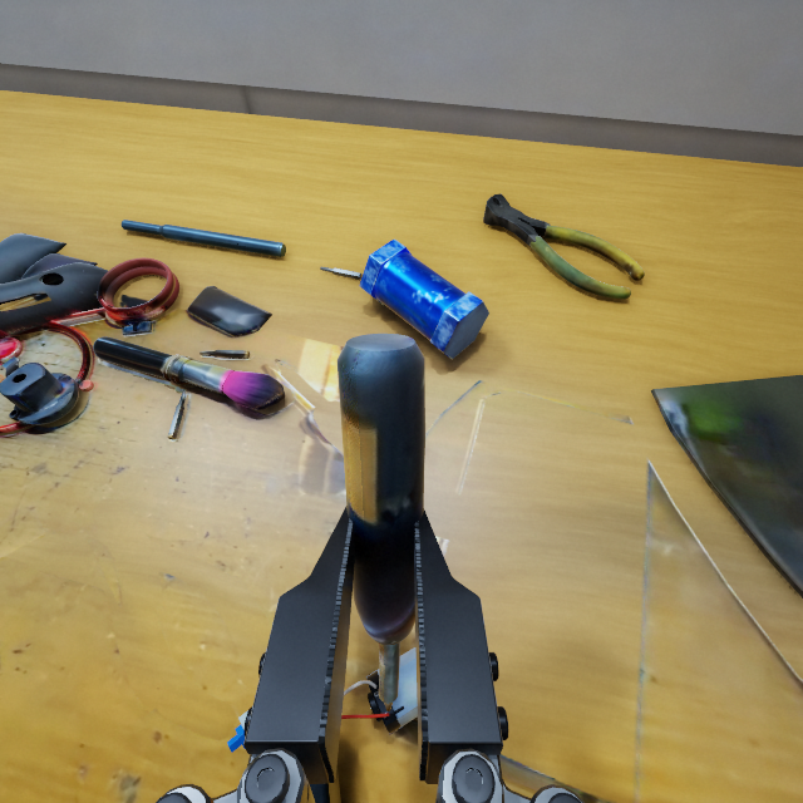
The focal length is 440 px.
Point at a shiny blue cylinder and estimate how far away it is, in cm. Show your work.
Position in the image: (385, 276)
Edge pixels: (371, 254), (476, 337)
Size in the image = sqrt((476 - 371)**2 + (337 - 254)**2) = 134 px
True size ~ 7.5 cm
Distance from the camera = focal length * true size / size in the image = 440 * 7.5 / 134 = 24.6 cm
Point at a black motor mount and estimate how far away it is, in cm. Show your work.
Position in the image: (59, 395)
Edge pixels: (29, 362), (51, 422)
Size in the image = sqrt((51 - 29)**2 + (422 - 362)**2) = 64 px
True size ~ 3.2 cm
Distance from the camera = focal length * true size / size in the image = 440 * 3.2 / 64 = 22.0 cm
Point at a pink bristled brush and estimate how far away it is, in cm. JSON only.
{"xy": [124, 353], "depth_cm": 24.2}
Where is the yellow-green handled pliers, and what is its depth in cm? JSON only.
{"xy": [530, 236], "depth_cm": 29.2}
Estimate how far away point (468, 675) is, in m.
0.08
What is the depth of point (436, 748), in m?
0.07
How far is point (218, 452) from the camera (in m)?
0.23
